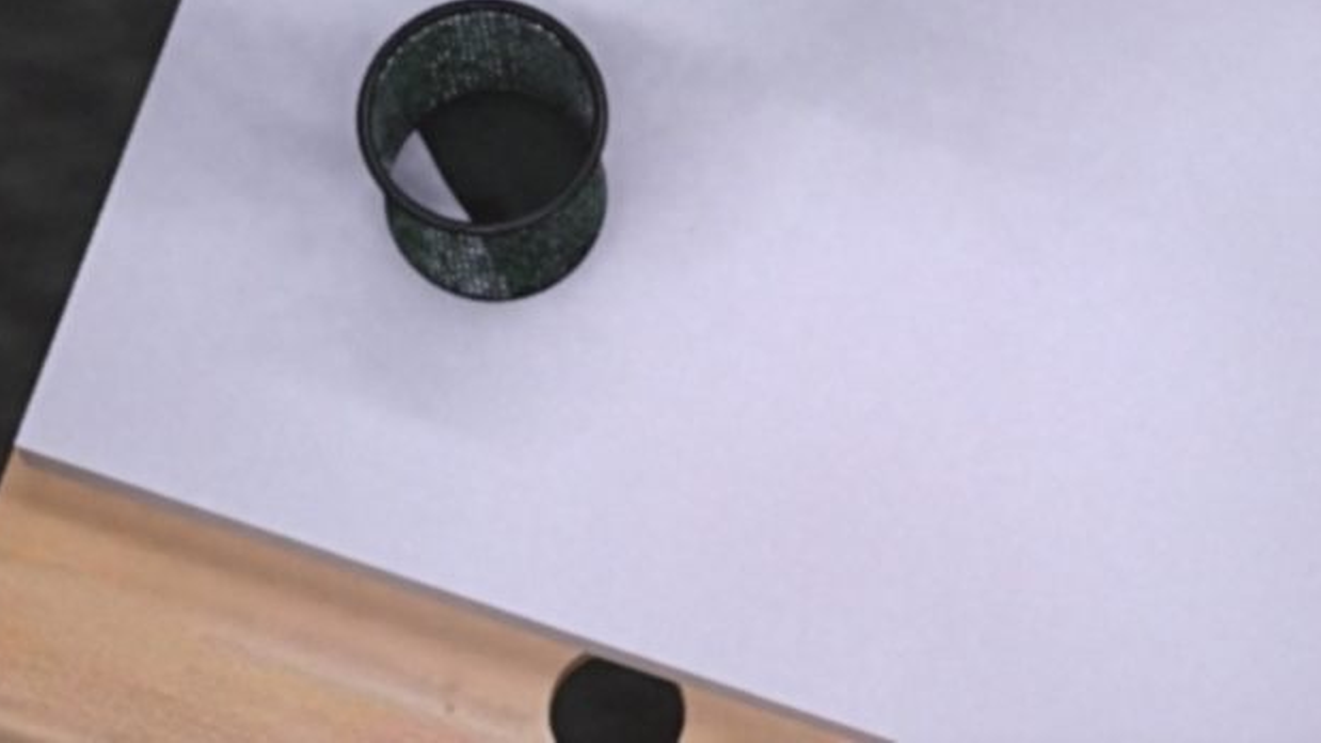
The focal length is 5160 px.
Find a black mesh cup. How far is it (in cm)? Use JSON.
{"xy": [549, 154], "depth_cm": 194.6}
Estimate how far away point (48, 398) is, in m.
1.908
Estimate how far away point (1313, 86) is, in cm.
196.2
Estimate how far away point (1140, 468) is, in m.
1.914
